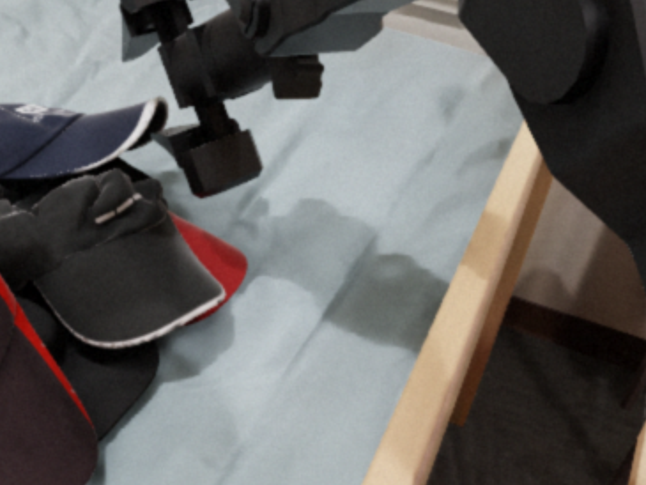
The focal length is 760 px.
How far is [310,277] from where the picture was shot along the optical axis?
0.650 meters

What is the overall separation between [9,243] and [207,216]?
231 mm

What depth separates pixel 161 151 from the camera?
77.3cm

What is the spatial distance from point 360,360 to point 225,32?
24.3 cm

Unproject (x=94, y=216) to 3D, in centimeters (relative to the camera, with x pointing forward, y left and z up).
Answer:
(53.9, 16.4, 1.8)

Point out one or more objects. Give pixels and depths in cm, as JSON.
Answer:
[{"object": "navy cap", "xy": [11, 137], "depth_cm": 58.2}, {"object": "black cap", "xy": [84, 261], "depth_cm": 52.6}]

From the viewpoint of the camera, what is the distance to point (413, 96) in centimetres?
93.9

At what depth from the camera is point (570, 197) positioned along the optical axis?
1.676m

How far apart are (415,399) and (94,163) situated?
363mm

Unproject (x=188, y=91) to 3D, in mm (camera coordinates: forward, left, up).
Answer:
(558, 99, 111)

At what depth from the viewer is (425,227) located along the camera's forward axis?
0.711m

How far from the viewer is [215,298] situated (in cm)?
54.7

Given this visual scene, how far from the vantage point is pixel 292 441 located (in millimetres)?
485

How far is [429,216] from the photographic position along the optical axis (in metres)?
0.728

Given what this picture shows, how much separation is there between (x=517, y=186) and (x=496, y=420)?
1.253 metres
